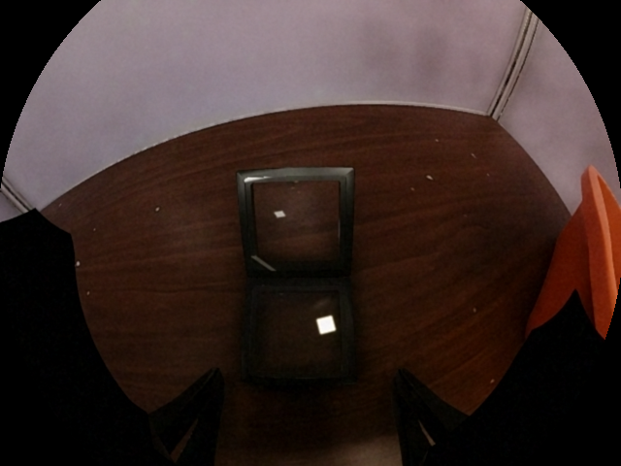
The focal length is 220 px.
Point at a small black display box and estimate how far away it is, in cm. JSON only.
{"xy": [314, 224], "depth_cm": 12.6}
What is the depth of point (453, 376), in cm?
10.4
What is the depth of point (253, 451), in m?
0.08
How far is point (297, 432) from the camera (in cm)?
9.2
